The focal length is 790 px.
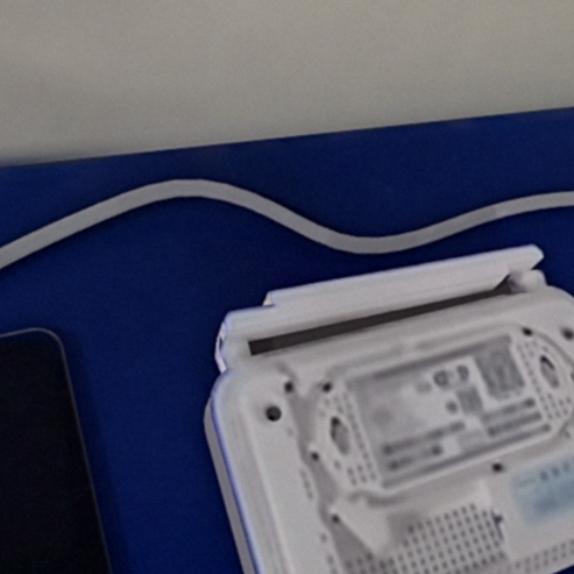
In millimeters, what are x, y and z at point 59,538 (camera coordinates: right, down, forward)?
(-82, 92, 303)

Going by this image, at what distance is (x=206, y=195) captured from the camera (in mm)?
370

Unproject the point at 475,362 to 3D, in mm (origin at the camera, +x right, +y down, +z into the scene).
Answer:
(81, 33, 333)

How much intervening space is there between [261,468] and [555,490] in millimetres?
122

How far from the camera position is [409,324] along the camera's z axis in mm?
344

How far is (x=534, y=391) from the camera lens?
33.3 cm

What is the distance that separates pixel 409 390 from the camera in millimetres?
322

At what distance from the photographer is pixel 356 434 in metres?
0.310

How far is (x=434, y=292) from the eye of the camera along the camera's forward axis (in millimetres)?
355

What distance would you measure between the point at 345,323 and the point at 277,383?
0.199ft

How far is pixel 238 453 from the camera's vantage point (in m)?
0.306

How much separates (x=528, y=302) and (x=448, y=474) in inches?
3.73

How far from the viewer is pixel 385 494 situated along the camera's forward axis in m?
0.302

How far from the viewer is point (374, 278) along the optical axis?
1.141 ft

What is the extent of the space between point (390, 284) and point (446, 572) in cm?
11.9

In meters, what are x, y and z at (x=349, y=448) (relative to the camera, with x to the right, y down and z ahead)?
(0.025, 0.062, 0.307)

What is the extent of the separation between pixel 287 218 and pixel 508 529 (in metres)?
0.168
